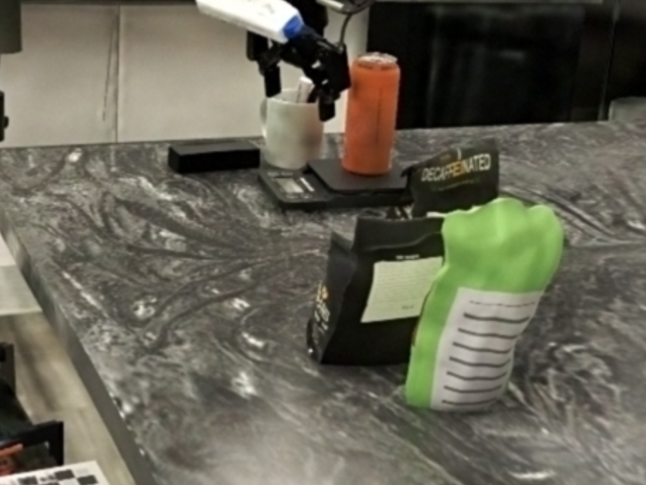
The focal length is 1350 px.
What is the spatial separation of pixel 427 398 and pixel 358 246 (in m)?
0.162

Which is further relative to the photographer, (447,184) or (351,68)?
(351,68)

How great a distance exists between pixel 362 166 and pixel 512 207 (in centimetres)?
59.2

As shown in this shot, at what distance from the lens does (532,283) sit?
1208 mm

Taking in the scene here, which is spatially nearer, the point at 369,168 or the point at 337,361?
the point at 337,361

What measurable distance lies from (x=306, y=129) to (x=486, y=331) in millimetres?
727

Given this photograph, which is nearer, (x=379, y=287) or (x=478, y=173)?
(x=379, y=287)

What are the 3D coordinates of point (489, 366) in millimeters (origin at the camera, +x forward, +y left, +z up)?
(1228, -152, -114)

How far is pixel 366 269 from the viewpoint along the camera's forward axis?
4.021 feet

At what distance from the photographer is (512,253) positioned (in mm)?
1194

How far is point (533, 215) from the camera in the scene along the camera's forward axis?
4.021 ft

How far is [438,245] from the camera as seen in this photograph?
1.243m

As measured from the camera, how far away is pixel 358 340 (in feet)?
4.233

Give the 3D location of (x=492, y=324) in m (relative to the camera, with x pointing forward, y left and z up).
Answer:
(1.206, -0.152, -0.074)

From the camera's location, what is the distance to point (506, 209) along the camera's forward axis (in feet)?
3.938

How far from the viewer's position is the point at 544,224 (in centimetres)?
122.3

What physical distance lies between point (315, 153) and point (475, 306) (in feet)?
2.429

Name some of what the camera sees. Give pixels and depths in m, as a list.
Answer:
- orange drink can (378, 123): 1.760 m
- black oblong block (243, 149): 1.872 m
- green bag (516, 265): 1.196 m
